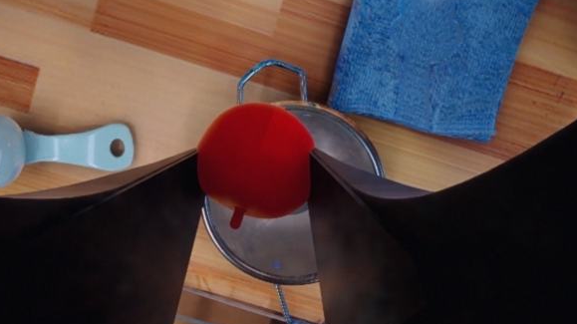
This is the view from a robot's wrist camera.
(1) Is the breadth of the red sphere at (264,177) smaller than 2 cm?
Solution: No
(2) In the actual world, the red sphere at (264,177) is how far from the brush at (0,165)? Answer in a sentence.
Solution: It comes to 15.5 cm.
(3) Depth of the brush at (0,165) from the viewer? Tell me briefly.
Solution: 15.9 cm or so.
